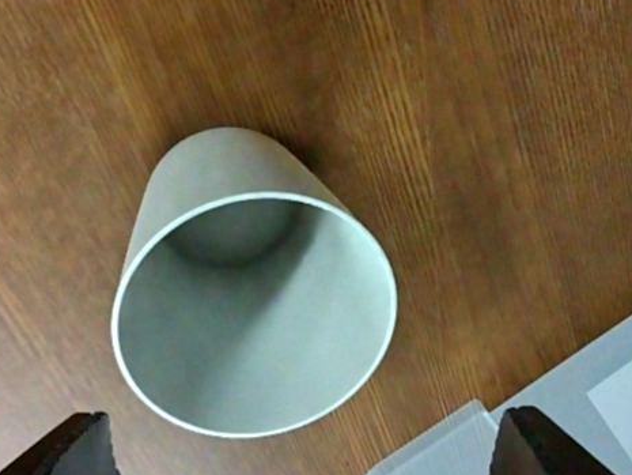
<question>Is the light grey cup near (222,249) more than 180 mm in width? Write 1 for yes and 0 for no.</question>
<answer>0</answer>
